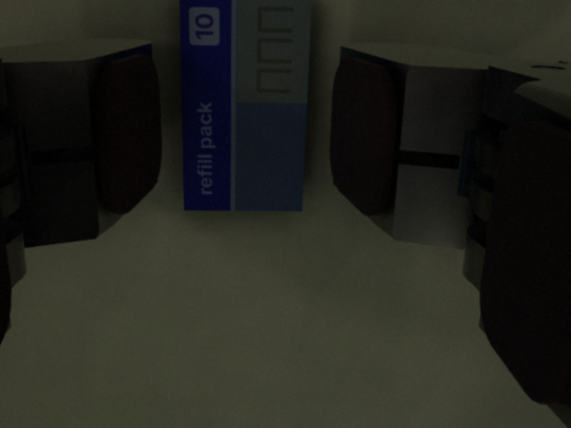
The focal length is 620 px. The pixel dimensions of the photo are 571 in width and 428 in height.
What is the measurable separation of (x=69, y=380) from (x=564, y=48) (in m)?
0.178

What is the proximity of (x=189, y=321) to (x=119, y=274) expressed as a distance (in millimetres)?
26

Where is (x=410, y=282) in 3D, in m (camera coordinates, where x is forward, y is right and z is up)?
(0.193, 0.039, -0.021)

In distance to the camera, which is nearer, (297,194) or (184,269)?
(297,194)

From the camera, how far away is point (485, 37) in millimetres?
168

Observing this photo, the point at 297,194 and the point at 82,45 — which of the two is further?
the point at 297,194

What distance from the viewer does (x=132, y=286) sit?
0.187 m

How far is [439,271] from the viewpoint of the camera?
19.2 centimetres

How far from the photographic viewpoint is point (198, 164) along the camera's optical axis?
16.0 cm

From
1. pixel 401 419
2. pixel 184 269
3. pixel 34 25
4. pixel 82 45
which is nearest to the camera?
pixel 82 45

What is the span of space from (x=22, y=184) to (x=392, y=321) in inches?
5.02

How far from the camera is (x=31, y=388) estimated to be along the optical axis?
19.7 centimetres

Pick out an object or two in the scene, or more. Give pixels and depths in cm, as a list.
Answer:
- blue staple box (228, 127): 15.7 cm

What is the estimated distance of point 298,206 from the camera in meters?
0.166

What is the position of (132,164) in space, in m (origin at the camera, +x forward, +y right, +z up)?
(0.123, -0.031, 0.010)

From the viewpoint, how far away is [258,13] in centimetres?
14.8

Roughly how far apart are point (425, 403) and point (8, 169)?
16.0 centimetres

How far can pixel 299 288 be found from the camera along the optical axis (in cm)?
19.1
